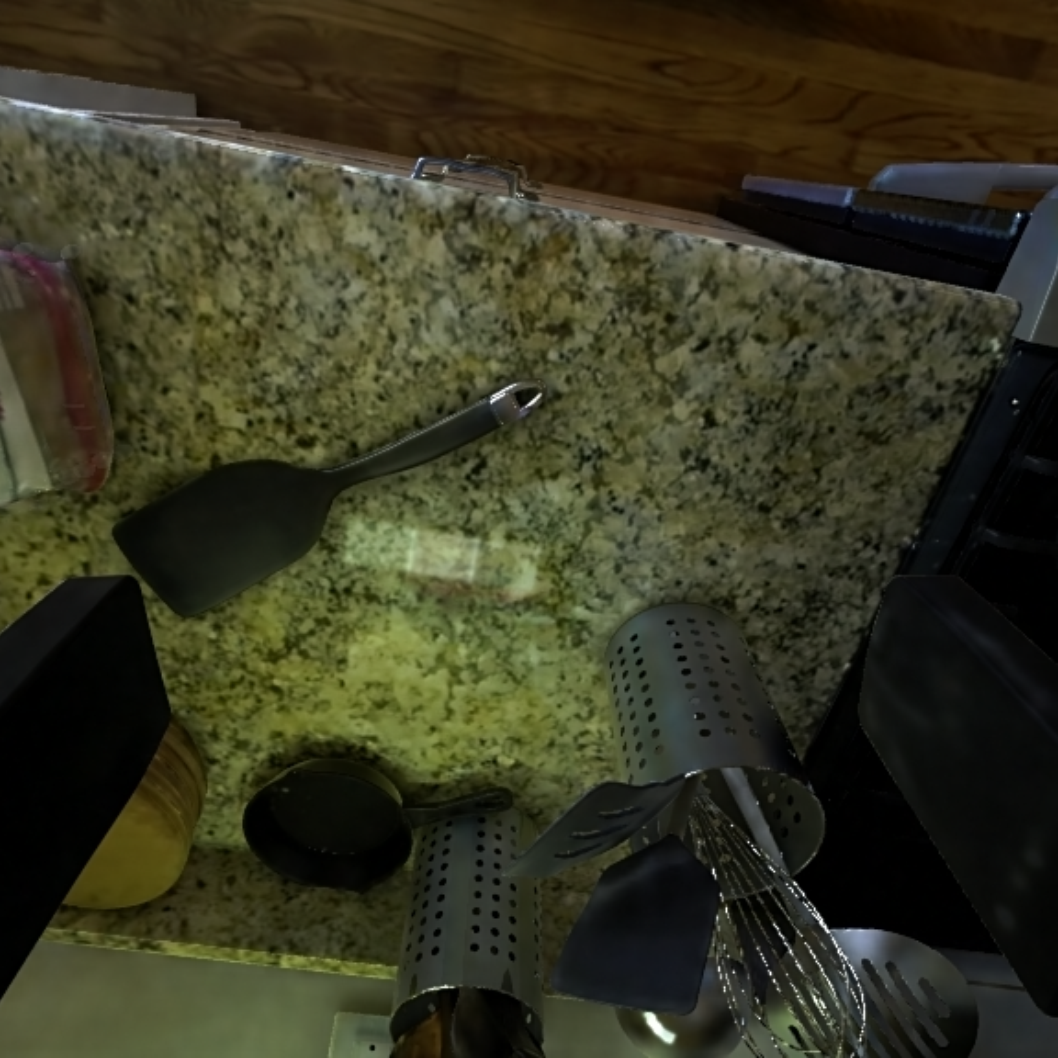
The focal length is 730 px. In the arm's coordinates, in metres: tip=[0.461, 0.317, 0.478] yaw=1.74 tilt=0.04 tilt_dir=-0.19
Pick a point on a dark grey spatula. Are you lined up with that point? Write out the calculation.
Dark grey spatula: pixel (640, 921)
Spot straight below the gripper: (519, 238)
Gap right in the image ≈ 0.068 m
Gap up in the image ≈ -0.321 m
Image right, in the arm's axes = (cos(yaw), sin(yaw)) = (cos(1.74), sin(1.74)) = (-0.168, 0.986)
Image up, in the arm's axes = (-sin(yaw), cos(yaw)) = (-0.986, -0.168)
Move = gap right * image right + gap up * image up = 0.068 * (-0.168, 0.986) + (-0.321) * (-0.986, -0.168) = (0.305, 0.121) m
Goal = tip + move = (0.461, 0.317) + (0.305, 0.121) = (0.766, 0.438) m
Length of the move = sqrt(0.305^2 + 0.121^2) = 0.328 m
Lined up (within 0.02 m)? 0.328 >= 0.02, so no
